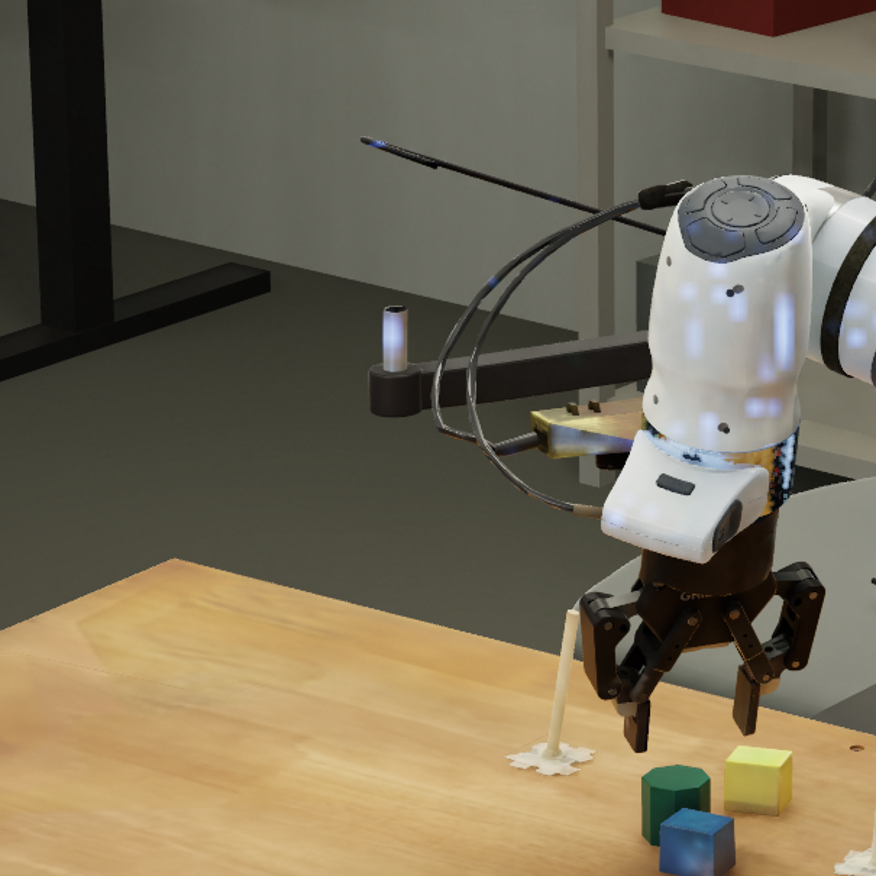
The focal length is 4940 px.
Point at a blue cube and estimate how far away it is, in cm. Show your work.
Pixel: (691, 852)
Endpoints: (660, 837), (735, 852)
Apparent span = √((735 - 660)² + (852 - 837)²) = 76 px
Physical span ≈ 4.5 cm
Depth = focal length · physical span / apparent span = 4940 · 4.5 / 76 = 292.5 cm
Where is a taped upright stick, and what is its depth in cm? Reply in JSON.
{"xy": [855, 863], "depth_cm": 284.2}
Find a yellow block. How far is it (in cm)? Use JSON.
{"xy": [747, 778], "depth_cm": 291.6}
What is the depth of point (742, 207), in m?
2.67
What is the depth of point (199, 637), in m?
3.19
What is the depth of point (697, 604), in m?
2.79
